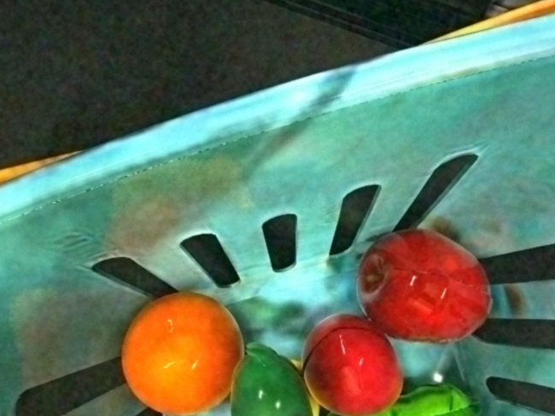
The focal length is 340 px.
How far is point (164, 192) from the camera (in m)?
0.094
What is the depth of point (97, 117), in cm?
22.7
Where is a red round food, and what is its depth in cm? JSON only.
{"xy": [361, 390], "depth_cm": 14.7}
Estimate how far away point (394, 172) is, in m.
0.115
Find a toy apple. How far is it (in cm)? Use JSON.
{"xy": [409, 254], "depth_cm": 14.9}
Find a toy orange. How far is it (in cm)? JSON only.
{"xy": [195, 355], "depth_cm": 14.5}
